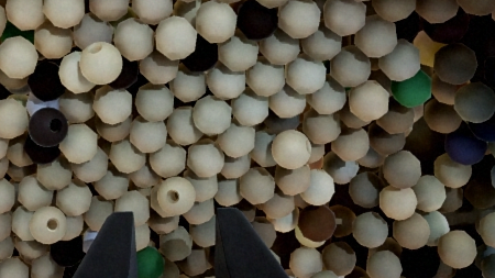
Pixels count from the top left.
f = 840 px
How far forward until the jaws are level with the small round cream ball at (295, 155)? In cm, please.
0.8 cm
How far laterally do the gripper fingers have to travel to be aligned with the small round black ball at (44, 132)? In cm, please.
left 1.7 cm
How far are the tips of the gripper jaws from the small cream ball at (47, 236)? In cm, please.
2.0 cm
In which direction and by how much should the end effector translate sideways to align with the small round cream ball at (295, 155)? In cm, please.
right 1.7 cm
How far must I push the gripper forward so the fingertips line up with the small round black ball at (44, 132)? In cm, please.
0.8 cm
